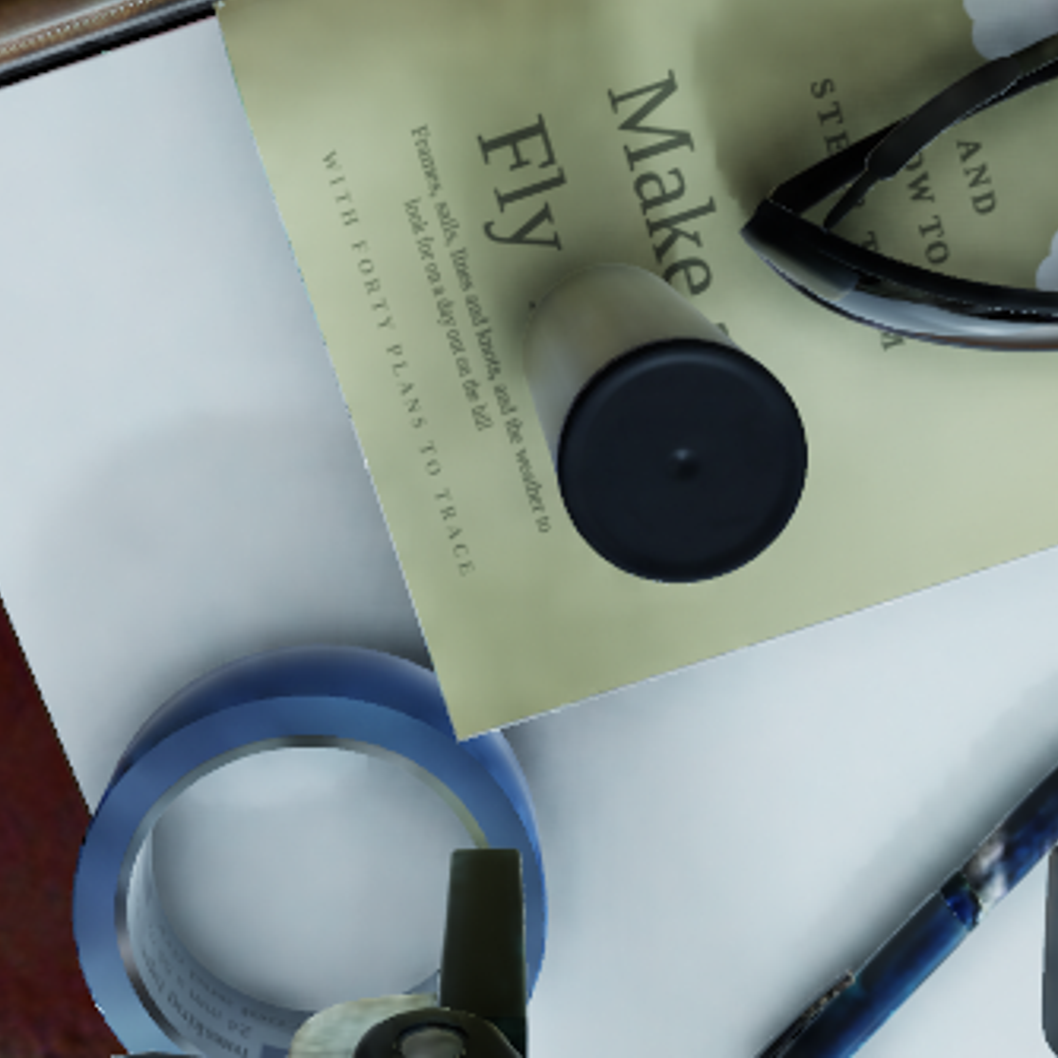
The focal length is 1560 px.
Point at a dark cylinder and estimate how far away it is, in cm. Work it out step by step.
Position in the image: (635, 388)
Opposite edges: (570, 522), (728, 336)
Span in pixels = √((728 - 570)² + (522 - 336)²) = 244 px
Actual span ≈ 3.1 cm
Distance from the camera = focal length × actual span / span in pixels = 1560 × 3.1 / 244 = 19.8 cm
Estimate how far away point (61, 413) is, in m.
0.310
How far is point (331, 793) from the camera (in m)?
0.327
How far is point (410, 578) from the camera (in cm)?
28.2
